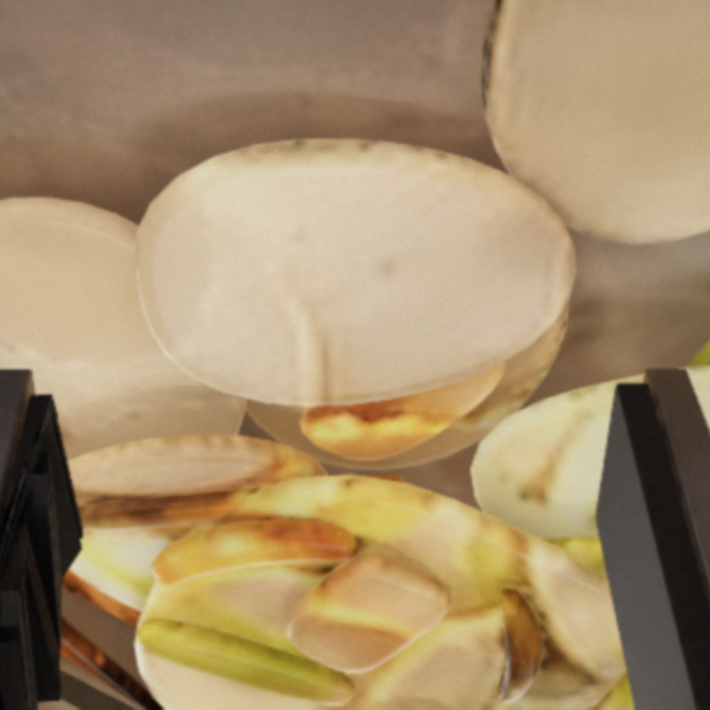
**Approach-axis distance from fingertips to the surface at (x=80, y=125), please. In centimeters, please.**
3.6 centimeters

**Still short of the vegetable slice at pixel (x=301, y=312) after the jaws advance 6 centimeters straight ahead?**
Nope

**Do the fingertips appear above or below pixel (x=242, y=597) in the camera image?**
Above

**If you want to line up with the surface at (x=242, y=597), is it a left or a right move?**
Left

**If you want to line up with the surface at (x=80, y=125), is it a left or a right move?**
Left

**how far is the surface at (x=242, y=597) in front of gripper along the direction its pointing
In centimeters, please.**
2.1 centimeters

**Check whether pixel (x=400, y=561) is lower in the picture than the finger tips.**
Yep

